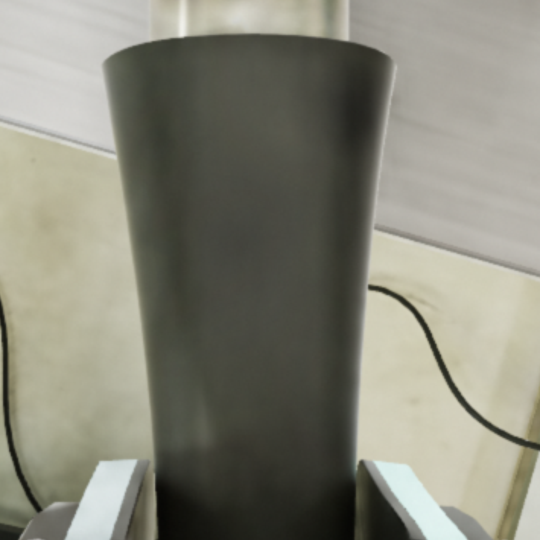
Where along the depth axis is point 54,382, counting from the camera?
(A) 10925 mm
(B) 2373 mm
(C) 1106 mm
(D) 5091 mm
C
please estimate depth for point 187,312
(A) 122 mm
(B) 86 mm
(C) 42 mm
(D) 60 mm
A
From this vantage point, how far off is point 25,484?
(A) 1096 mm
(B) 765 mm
A
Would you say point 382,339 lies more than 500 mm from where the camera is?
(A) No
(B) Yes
B
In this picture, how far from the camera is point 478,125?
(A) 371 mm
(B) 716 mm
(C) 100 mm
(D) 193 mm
D
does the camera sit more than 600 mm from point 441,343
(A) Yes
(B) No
A
